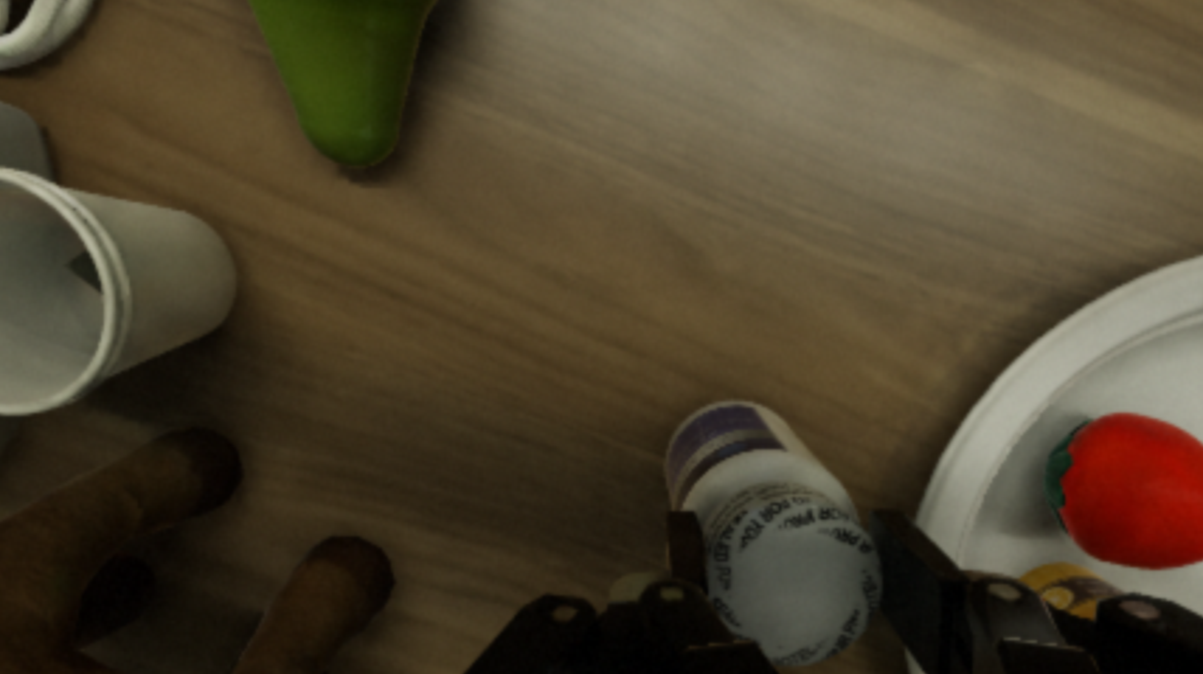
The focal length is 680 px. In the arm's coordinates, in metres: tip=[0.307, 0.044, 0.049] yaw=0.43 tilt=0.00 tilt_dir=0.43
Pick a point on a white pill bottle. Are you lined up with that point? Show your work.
White pill bottle: pixel (726, 433)
Spot straight below the gripper: (738, 457)
Offset right in the image ≈ -0.009 m
Offset up in the image ≈ 0.018 m
Image right, in the arm's axes = (cos(yaw), sin(yaw)) = (cos(0.43), sin(0.43)) = (0.909, 0.417)
Image up, in the arm's axes = (-sin(yaw), cos(yaw)) = (-0.417, 0.909)
Move = offset right × image right + offset up × image up = -0.009 × (0.909, 0.417) + 0.018 × (-0.417, 0.909) = (-0.016, 0.013) m
Target = tip + move = (0.307, 0.044) + (-0.016, 0.013) = (0.291, 0.057) m
Length of the move = √((-0.016)² + 0.013²) = 0.021 m
Lined up (within 0.02 m)? 0.021 ≥ 0.02, so no
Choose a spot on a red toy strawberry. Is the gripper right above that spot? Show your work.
Red toy strawberry: pixel (1108, 484)
Spot straight below the gripper: (738, 457)
Offset right in the image ≈ 0.098 m
Offset up in the image ≈ 0.002 m
Image right, in the arm's axes = (cos(yaw), sin(yaw)) = (cos(0.43), sin(0.43)) = (0.909, 0.417)
Image up, in the arm's axes = (-sin(yaw), cos(yaw)) = (-0.417, 0.909)
Move = offset right × image right + offset up × image up = 0.098 × (0.909, 0.417) + 0.002 × (-0.417, 0.909) = (0.088, 0.043) m
Target = tip + move = (0.307, 0.044) + (0.088, 0.043) = (0.395, 0.087) m
Length of the move = √(0.088² + 0.043²) = 0.098 m
Lined up (within 0.02 m)? 0.098 ≥ 0.02, so no
